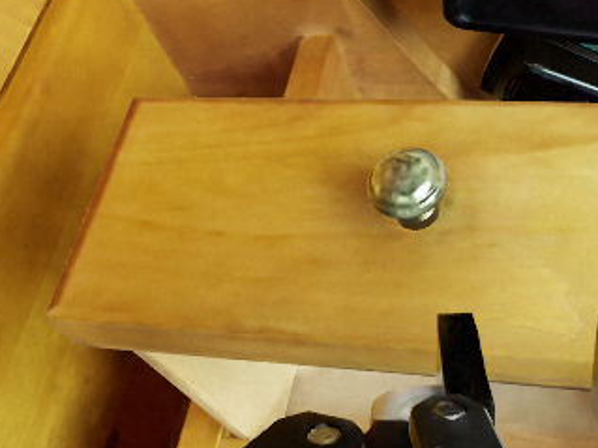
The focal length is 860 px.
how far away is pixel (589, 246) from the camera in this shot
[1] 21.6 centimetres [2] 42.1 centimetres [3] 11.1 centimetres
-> [1] 21.6 centimetres
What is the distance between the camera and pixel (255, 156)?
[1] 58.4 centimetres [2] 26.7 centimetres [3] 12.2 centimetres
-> [2] 26.7 centimetres
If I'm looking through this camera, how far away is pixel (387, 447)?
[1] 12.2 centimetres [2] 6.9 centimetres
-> [1] 12.2 centimetres
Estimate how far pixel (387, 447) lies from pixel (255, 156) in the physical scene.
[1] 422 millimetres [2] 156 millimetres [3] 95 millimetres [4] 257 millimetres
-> [2] 156 millimetres
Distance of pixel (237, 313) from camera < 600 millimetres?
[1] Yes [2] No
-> [1] Yes
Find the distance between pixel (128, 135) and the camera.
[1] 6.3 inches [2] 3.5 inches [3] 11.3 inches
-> [3] 11.3 inches
